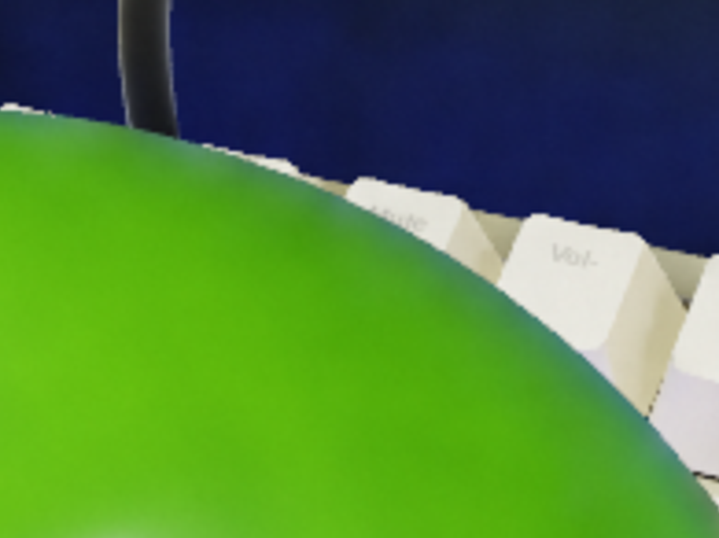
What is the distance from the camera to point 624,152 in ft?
1.21

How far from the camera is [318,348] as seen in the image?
91mm

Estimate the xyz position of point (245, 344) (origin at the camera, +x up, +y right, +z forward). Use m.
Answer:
(-0.002, -0.004, 0.089)

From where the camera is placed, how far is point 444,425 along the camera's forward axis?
0.09 m

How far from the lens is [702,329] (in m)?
0.28

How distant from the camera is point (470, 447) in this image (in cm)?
9.2

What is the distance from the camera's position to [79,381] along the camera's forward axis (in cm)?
8.5

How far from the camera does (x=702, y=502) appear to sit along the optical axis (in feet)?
0.34

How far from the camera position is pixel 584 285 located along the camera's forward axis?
282 mm

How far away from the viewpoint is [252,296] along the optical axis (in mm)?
91
